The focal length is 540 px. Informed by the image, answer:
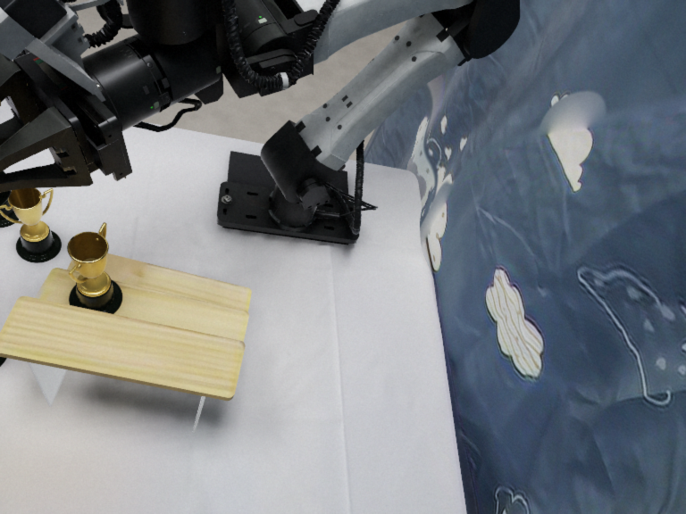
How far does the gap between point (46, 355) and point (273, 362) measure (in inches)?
10.59

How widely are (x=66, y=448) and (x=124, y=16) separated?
415mm

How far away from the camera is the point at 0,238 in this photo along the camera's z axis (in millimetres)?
634

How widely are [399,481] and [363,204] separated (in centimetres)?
33.5

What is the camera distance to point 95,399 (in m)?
0.574

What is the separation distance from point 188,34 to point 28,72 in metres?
0.110

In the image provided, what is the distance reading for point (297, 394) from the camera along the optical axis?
0.643 meters

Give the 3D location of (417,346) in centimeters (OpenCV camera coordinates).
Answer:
(10.1, 12.2, 72.9)

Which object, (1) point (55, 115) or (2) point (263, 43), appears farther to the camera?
(2) point (263, 43)

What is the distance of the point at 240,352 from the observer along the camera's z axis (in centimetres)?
49.7

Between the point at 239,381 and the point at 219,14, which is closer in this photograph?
the point at 219,14

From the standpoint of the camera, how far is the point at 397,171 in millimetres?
895

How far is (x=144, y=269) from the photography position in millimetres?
610

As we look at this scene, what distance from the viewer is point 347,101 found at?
1.981 feet

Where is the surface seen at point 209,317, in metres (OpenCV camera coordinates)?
(-0.138, 0.062, 0.555)

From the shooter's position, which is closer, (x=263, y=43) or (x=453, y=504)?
(x=263, y=43)

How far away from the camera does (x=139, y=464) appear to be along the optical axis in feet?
1.819

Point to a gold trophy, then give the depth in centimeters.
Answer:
(89, 246), 47.5 centimeters
